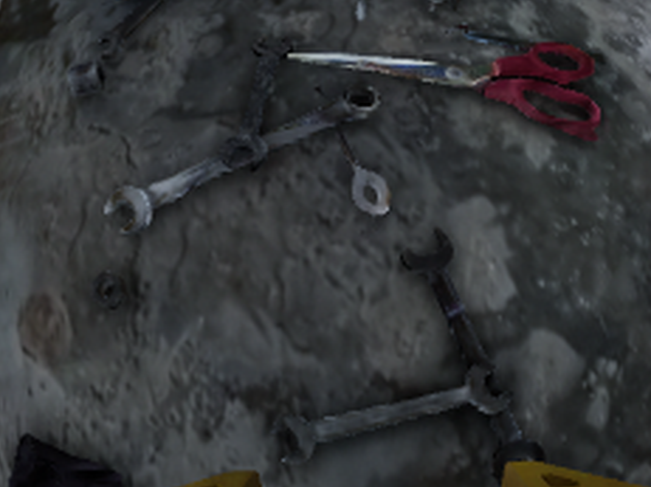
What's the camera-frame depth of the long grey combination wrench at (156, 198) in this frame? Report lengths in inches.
12 inches.
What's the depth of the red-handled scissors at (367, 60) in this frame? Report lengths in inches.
13 inches.
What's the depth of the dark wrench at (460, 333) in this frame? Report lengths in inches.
11 inches.
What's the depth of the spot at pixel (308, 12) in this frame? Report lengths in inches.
14 inches.
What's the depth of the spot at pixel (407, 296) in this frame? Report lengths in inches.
11 inches.
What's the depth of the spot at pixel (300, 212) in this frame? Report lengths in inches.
12 inches.
